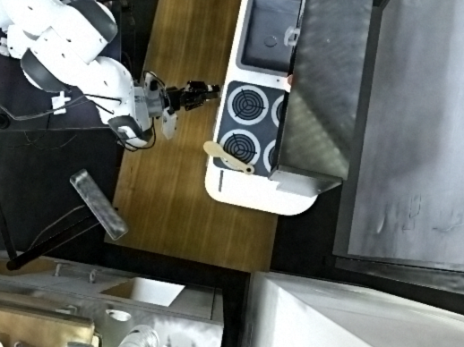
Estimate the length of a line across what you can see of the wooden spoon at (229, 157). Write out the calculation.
Real size ≈ 16.0 cm
Opposite edges: (203, 143), (254, 170)
Size in the image = √((254 - 203)² + (170 - 143)²) = 58 px
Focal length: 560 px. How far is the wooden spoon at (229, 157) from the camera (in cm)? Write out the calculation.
Depth = focal length × real size / size in the image = 560 × 16.0 / 58 = 154.5 cm
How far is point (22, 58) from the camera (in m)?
1.14
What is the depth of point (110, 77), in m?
1.17
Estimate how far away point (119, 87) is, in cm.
119.2
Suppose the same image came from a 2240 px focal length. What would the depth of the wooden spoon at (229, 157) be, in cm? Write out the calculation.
Depth = focal length × real size / size in the image = 2240 × 16.0 / 58 = 617.9 cm
